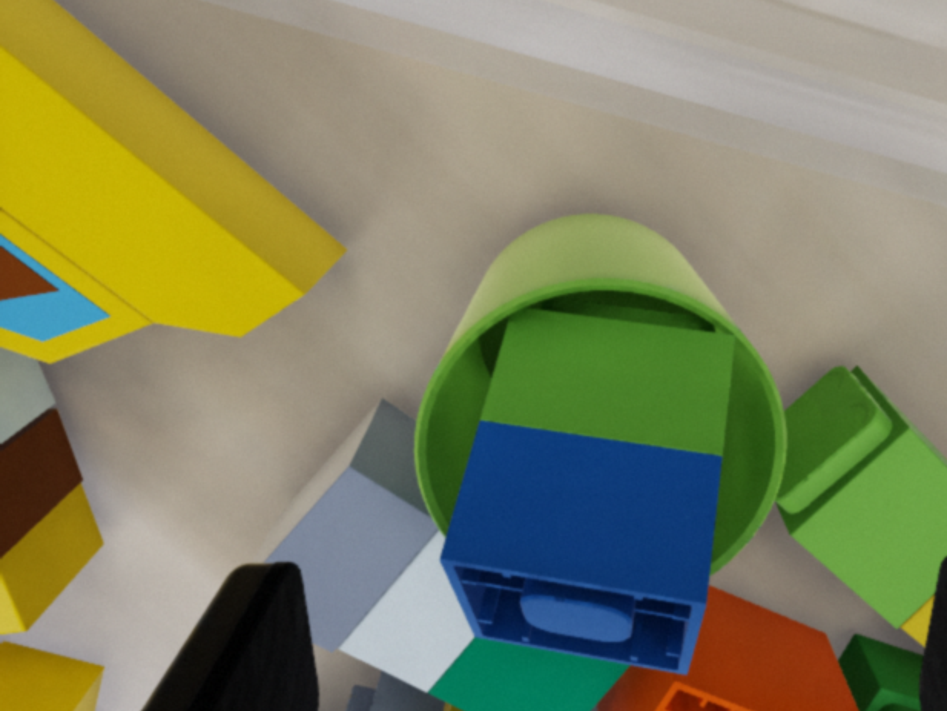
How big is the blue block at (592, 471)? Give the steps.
Real span: about 5.2 cm
Opposite edges: (560, 652), (622, 305)
Span in pixels = sqrt((622 - 560)^2 + (652 - 305)^2) = 352 px
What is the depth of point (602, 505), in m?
0.10
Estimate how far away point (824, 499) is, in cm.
16.3
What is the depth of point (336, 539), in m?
0.16
